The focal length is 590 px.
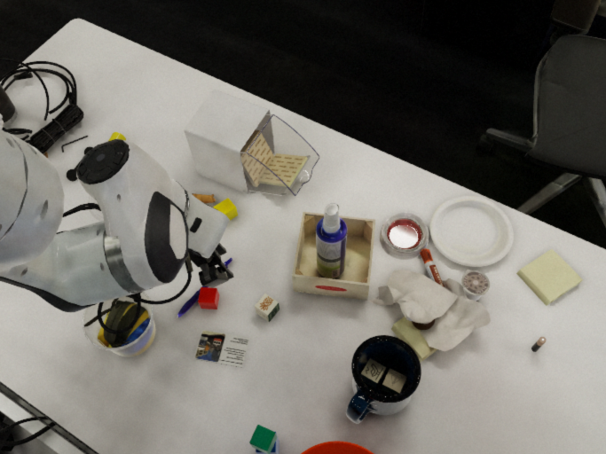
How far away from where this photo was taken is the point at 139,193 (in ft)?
2.24

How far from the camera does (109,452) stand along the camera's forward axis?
927 millimetres

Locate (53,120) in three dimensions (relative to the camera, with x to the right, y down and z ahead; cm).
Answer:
(-52.2, -22.4, 123.6)

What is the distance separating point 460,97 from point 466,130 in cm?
16.6

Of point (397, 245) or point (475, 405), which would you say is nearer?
point (475, 405)

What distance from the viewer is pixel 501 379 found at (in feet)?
3.17

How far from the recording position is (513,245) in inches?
43.10

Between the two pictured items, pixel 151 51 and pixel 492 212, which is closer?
pixel 492 212

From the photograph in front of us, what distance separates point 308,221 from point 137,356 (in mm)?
379

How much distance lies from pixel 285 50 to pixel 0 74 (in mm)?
1199

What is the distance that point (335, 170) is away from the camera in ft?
3.93

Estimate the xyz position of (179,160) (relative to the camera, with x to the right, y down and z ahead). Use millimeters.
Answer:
(-256, -139, 1225)

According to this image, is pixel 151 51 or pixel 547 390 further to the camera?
pixel 151 51

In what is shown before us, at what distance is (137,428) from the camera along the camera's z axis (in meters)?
0.94

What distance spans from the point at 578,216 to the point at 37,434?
5.758 feet

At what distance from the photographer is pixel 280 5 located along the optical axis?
8.656 ft

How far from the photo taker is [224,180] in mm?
1172
